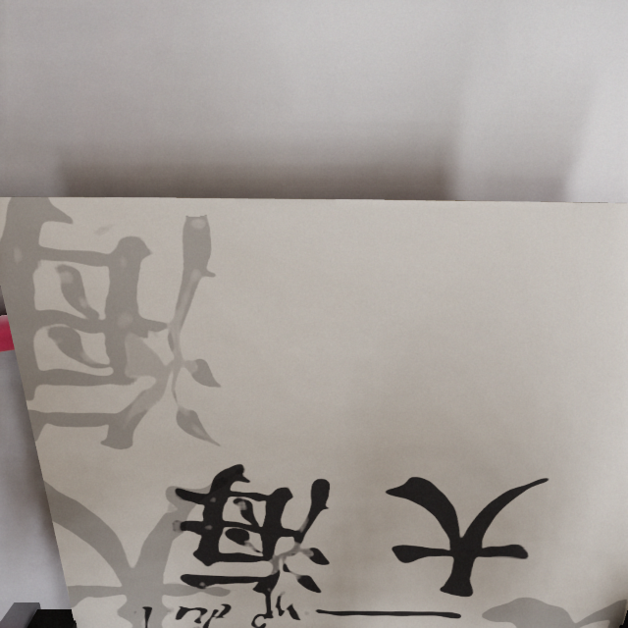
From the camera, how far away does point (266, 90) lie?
0.097 metres

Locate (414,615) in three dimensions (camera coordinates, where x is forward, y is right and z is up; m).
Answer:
(0.095, 0.017, -0.051)

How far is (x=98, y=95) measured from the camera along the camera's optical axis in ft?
0.314

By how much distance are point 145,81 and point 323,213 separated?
0.048m

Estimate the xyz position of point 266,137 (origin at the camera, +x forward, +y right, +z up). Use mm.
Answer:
(100, -8, 31)

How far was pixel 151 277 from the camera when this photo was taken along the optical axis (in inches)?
2.84

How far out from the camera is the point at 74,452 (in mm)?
82

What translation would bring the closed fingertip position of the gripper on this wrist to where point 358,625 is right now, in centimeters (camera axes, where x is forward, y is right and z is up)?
(-2.2, 0.2, 0.2)

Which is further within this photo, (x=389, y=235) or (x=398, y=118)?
(x=398, y=118)

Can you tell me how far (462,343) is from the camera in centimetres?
7.5

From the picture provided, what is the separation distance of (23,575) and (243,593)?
6.2 cm

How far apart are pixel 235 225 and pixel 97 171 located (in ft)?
0.147

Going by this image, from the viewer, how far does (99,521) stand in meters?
0.087

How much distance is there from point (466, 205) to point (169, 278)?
38 millimetres

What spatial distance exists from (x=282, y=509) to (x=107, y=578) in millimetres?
32

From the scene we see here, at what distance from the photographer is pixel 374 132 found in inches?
3.95

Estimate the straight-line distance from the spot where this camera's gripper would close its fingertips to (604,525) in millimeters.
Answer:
55

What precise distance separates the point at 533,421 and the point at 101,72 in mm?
88

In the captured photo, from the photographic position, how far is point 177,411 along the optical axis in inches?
3.14

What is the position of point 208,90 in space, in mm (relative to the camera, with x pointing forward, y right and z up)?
(96, -18, 38)

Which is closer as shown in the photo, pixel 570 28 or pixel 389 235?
pixel 389 235

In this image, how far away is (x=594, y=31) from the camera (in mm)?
96

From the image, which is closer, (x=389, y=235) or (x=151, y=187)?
(x=389, y=235)

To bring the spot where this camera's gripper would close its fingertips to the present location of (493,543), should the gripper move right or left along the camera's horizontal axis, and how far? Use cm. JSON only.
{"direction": "right", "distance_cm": 2.3}
